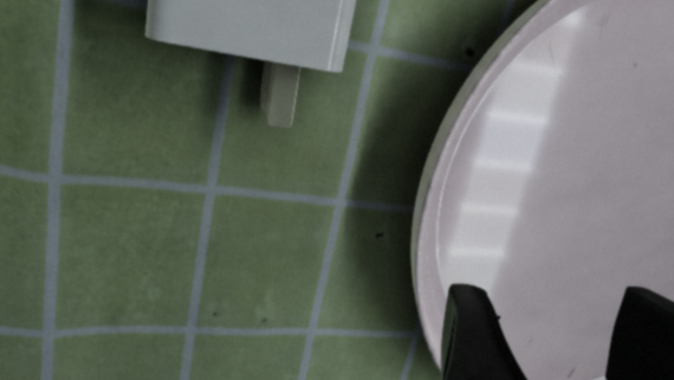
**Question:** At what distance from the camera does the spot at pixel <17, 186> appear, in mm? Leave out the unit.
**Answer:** 137

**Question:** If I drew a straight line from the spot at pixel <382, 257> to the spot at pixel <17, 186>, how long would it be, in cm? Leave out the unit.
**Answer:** 10.8

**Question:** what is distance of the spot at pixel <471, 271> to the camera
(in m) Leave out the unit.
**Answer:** 0.185

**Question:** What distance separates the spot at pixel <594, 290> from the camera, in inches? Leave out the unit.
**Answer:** 8.0

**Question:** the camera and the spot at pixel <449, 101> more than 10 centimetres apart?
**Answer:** Yep.

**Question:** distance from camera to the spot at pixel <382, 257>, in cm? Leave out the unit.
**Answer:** 17.7

